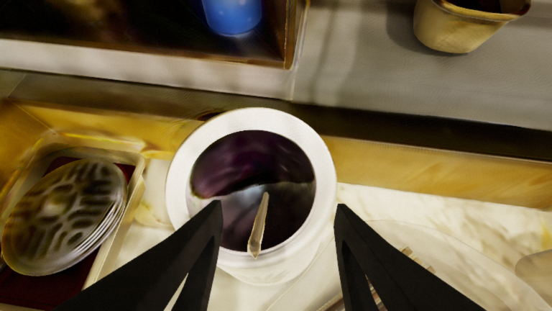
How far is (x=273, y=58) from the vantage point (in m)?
0.23

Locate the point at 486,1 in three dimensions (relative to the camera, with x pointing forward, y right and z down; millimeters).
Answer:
(217, 184, -134)

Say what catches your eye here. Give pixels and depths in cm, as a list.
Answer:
- thin brown stick [253, 242]: 13.9 cm

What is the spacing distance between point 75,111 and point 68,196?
96 millimetres

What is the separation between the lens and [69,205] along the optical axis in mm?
275

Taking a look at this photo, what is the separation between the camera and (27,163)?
310 mm

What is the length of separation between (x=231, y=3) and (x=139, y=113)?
0.486 ft

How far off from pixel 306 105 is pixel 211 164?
11.9 centimetres

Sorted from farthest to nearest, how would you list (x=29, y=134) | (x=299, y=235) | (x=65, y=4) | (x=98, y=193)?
(x=29, y=134) > (x=98, y=193) > (x=65, y=4) > (x=299, y=235)

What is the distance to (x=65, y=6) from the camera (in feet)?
0.75

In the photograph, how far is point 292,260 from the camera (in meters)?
0.18

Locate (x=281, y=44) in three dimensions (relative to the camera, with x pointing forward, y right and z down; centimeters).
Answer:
(23.6, 0.5, -10.5)

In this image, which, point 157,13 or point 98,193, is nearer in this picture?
point 157,13

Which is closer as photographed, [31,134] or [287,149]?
[287,149]

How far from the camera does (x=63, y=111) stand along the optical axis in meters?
0.29

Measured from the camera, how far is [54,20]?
24.4cm

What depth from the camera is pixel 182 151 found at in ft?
0.66

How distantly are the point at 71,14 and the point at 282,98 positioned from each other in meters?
0.22
